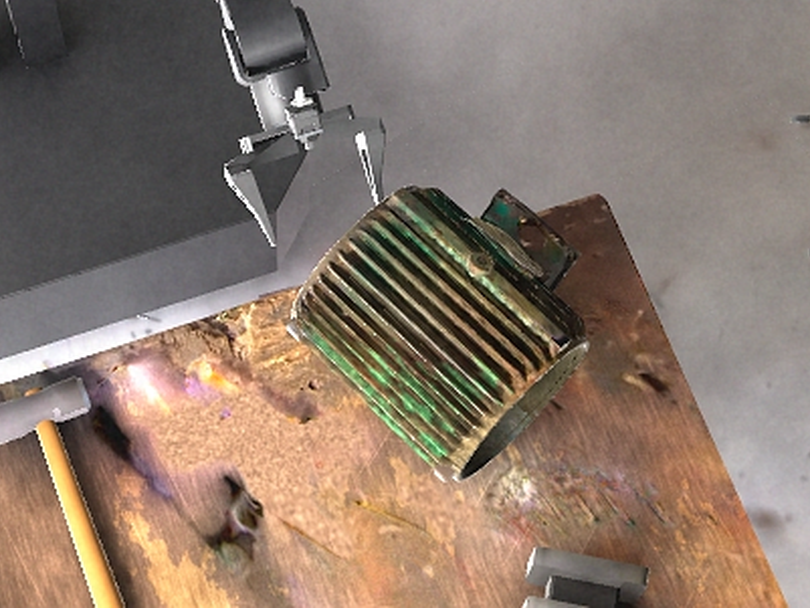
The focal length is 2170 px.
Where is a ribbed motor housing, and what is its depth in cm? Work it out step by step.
Location: (467, 390)
Opposite edges: (365, 403), (541, 220)
Size in pixels = √((541 − 365)² + (403 − 220)²) = 254 px
Actual size ≈ 23.3 cm
Distance = focal length × actual size ÷ size in pixels = 2170 × 23.3 ÷ 254 = 199.1 cm
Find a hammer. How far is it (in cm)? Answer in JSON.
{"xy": [95, 564], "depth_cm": 192.3}
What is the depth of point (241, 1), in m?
1.960
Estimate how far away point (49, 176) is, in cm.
248.2
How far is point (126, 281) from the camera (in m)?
2.514
